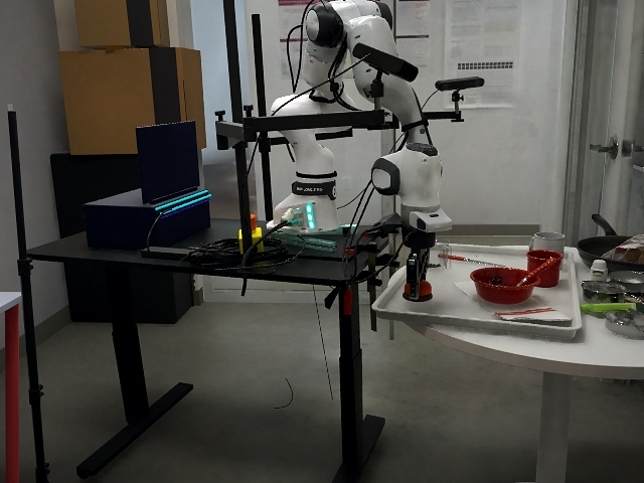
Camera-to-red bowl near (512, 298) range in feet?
4.7
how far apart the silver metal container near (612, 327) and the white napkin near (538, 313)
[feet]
0.5
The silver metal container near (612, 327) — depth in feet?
4.3
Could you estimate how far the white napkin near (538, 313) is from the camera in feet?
4.5
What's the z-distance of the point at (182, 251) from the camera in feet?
5.7
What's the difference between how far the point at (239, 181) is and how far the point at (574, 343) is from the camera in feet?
1.1
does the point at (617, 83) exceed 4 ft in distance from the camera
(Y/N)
Y.
